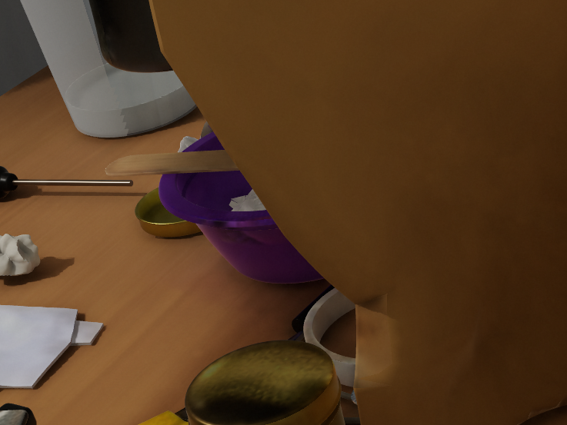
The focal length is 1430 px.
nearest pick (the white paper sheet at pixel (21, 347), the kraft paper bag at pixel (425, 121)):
the kraft paper bag
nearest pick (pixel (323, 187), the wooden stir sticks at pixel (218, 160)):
pixel (323, 187)
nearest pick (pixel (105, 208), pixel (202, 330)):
pixel (202, 330)
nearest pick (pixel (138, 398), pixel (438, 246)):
pixel (438, 246)
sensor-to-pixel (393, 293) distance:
57.2 cm
